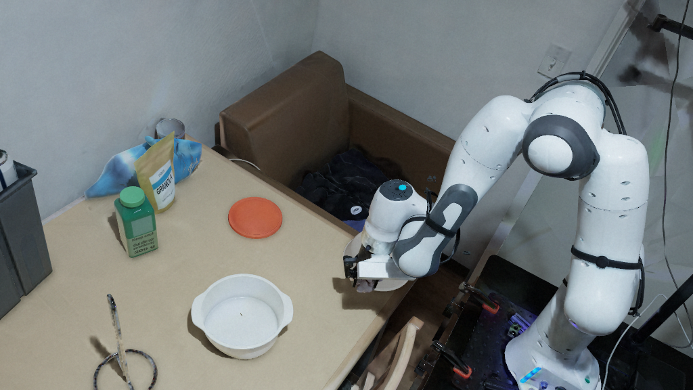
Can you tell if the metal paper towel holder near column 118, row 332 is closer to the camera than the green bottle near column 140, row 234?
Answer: yes
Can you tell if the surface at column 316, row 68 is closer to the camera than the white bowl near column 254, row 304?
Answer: no
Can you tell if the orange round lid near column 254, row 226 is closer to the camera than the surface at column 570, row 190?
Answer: yes
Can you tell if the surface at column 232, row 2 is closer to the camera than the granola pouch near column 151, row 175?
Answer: no
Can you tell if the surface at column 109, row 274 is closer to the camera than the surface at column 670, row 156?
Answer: yes
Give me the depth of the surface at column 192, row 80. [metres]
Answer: 1.81
